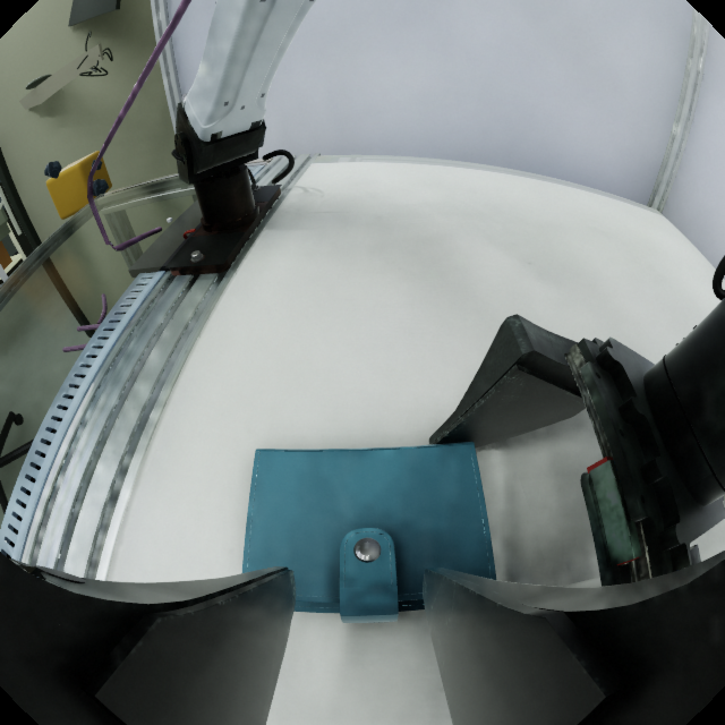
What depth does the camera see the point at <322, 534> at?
about 127 mm
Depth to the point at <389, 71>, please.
about 417 mm
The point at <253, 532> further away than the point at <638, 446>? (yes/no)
yes
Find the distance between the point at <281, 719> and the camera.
about 83 mm
